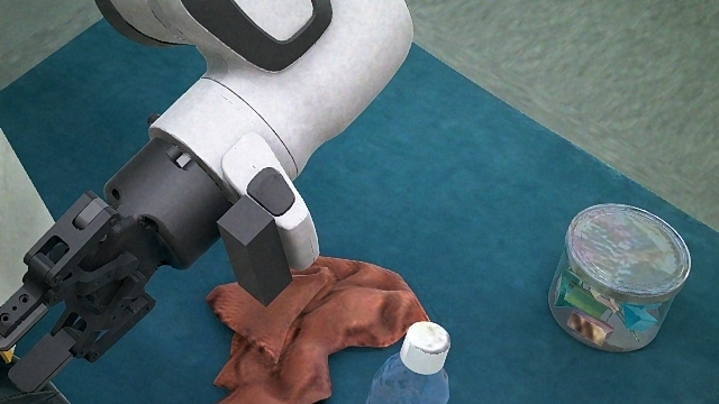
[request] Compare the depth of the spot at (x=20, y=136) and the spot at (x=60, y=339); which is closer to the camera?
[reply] spot at (x=60, y=339)
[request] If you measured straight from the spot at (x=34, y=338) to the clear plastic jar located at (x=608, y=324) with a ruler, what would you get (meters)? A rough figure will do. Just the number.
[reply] 0.5
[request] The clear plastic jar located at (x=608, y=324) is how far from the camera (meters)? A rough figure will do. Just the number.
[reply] 2.0
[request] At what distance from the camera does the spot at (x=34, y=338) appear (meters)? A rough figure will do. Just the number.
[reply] 1.8
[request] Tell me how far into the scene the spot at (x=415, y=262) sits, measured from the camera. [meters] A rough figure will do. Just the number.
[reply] 2.0
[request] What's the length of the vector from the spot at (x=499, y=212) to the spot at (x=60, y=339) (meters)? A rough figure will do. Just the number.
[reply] 0.6
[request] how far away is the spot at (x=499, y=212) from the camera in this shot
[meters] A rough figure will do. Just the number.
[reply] 2.1
